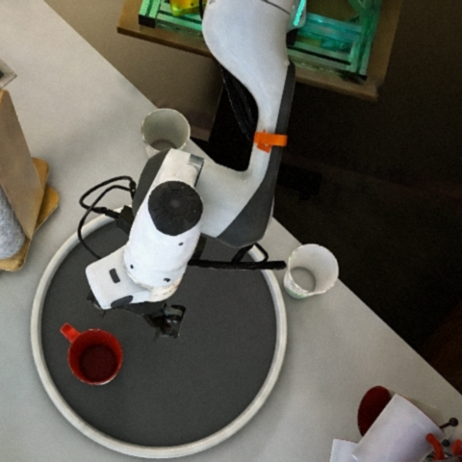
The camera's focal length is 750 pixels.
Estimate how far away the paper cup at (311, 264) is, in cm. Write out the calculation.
Actual size ≈ 9.2 cm
Endpoints: (311, 243), (311, 295)
Size in pixels = 295 − 243 = 52 px
Depth = focal length × actual size ÷ size in pixels = 750 × 9.2 ÷ 52 = 132.7 cm
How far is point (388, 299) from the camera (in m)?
2.287
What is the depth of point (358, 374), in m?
1.357
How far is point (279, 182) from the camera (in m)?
2.296
